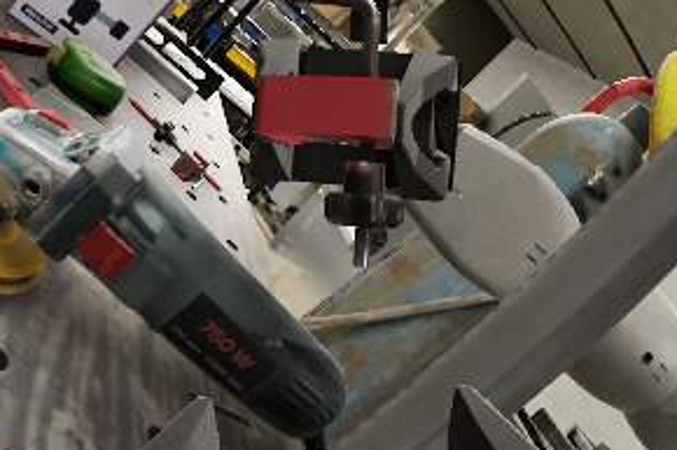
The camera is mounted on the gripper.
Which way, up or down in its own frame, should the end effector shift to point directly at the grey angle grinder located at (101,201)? down
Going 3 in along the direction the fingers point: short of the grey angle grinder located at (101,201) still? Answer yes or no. yes
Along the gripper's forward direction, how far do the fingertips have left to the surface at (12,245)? approx. 7.1 in
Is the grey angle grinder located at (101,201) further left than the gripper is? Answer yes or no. yes
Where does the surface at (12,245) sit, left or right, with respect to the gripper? left
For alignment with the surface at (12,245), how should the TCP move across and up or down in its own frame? left 7.0 in / down 2.5 in
